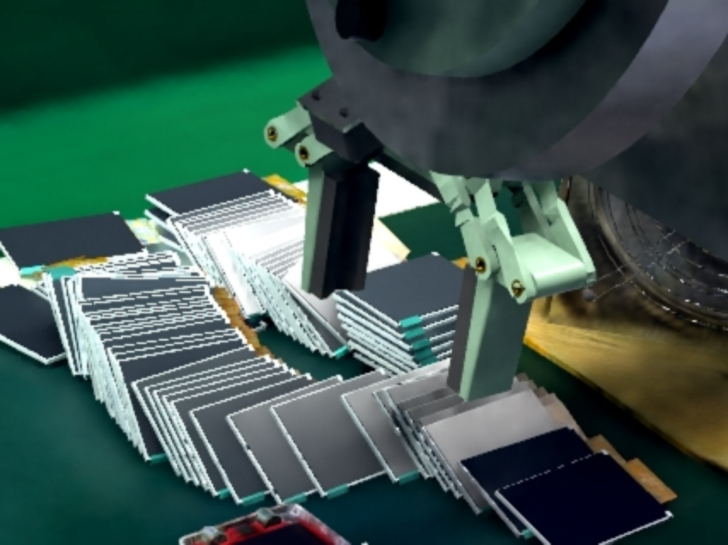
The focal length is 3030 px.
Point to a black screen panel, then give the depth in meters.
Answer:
(602,508), 1.209 meters

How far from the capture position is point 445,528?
1196 millimetres

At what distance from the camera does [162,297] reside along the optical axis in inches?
50.16

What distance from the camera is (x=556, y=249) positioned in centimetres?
107.1

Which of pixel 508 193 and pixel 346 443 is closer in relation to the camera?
pixel 346 443

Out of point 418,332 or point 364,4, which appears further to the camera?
point 418,332

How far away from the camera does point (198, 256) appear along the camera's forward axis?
1338 mm

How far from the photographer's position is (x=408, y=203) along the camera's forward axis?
1.451 meters

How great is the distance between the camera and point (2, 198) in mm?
1424

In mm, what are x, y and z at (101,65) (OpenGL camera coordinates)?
(-136, 107, -1571)

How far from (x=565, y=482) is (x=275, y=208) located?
22.7 centimetres

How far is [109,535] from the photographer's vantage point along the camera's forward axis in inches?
45.96

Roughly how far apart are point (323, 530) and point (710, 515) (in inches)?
6.51

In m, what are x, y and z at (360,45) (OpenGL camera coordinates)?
(-0.001, 0.044, -0.586)

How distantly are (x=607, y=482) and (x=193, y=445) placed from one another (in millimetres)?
168

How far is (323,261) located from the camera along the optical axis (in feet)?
3.758

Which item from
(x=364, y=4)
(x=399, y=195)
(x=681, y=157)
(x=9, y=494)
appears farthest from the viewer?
(x=399, y=195)

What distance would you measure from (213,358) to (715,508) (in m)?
0.213
